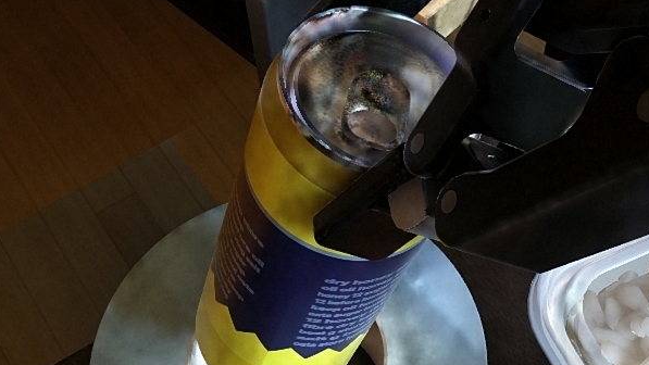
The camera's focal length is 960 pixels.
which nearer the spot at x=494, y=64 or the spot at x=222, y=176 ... the spot at x=494, y=64
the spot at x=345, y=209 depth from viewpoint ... 0.22 m
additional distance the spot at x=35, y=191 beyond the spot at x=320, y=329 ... 1.09 m
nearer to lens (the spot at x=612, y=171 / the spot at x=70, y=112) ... the spot at x=612, y=171
